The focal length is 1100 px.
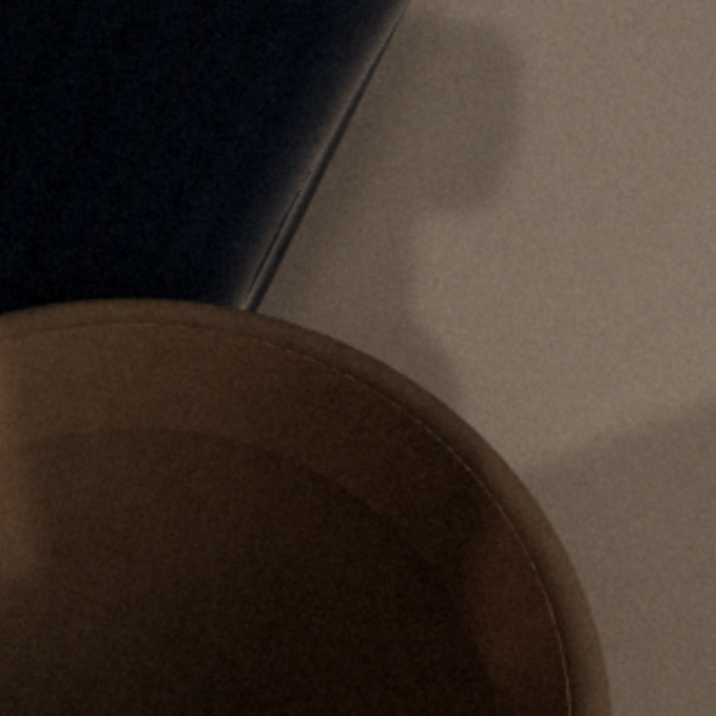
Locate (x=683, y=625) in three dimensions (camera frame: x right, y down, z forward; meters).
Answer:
(0.056, 0.047, 0.197)

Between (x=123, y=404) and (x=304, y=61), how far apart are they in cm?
4.2

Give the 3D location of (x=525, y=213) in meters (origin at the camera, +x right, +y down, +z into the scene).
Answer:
(0.027, -0.023, 0.188)

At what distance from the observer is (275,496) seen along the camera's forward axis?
0.422 ft

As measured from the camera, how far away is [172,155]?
4.56 inches

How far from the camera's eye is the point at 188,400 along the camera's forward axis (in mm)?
121

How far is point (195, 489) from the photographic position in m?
0.131

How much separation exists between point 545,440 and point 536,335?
0.018m

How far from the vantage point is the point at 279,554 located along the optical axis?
0.442ft

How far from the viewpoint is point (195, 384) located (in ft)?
0.391

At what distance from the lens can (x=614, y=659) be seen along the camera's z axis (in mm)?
195

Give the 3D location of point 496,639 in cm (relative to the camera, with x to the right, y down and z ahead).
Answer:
(1.3, 2.7, 10.6)

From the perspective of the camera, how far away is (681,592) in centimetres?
19.6

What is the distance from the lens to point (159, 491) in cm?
13.2
